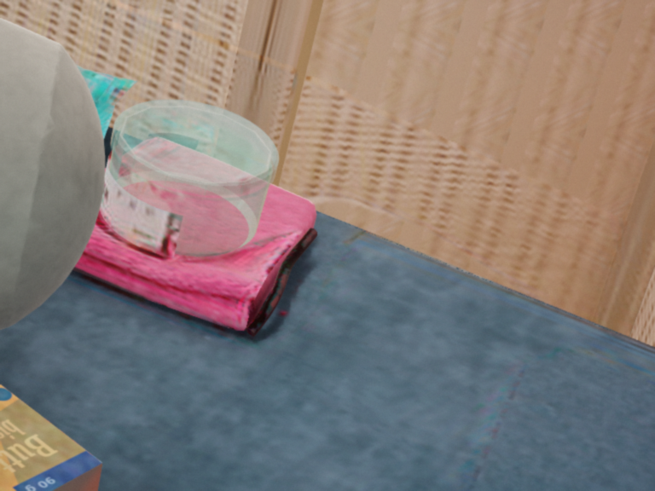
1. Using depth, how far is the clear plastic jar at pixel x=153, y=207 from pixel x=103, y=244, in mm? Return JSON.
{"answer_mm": 41}
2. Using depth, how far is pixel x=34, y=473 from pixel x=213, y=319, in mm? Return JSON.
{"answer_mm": 233}
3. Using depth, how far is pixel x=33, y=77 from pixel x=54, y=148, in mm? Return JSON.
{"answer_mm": 23}
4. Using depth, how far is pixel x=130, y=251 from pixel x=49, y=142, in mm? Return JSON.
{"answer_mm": 652}
